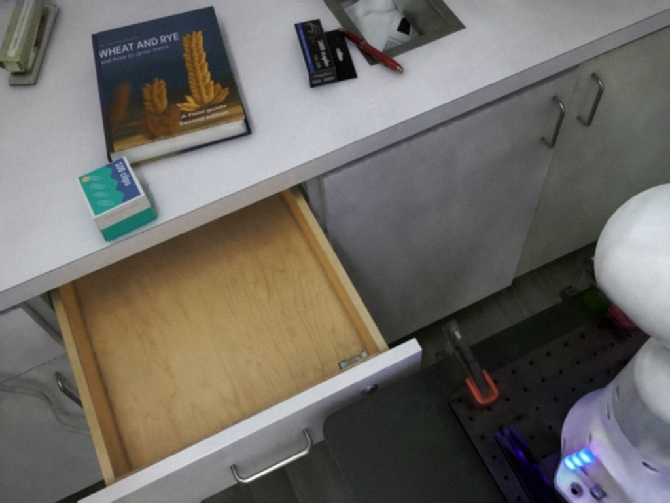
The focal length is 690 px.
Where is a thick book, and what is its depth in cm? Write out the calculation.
Pixel: (163, 65)
Opposite edges: (100, 104), (230, 67)
Apparent size = √((230 - 100)² + (104 - 67)²) = 135 px
Actual size ≈ 19.2 cm
Depth = focal length × actual size / apparent size = 690 × 19.2 / 135 = 98.1 cm
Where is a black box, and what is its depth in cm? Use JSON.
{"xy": [327, 71], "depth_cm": 99.6}
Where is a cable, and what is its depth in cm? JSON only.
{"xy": [33, 392], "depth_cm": 103.3}
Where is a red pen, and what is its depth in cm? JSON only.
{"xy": [347, 33], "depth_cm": 105.2}
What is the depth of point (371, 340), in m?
0.90
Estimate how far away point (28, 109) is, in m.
1.04
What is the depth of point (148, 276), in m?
1.06
